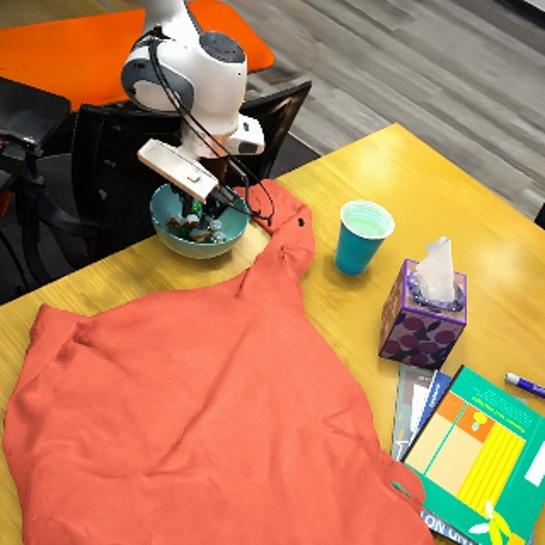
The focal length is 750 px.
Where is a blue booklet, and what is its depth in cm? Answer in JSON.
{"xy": [433, 399], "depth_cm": 119.7}
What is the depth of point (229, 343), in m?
1.179
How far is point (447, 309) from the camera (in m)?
1.164
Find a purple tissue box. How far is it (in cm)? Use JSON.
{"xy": [419, 322], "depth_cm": 117.6}
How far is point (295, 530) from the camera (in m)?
0.973
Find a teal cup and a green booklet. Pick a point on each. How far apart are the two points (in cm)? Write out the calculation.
Teal cup: pixel (363, 239), depth: about 128.0 cm
Green booklet: pixel (499, 438), depth: about 116.6 cm
Difference across the image: about 37.6 cm
Depth difference = 128.0 - 116.6 = 11.4 cm
Distance = sqrt(difference across the image^2 + depth difference^2) = sqrt(37.6^2 + 11.4^2) = 39.3 cm
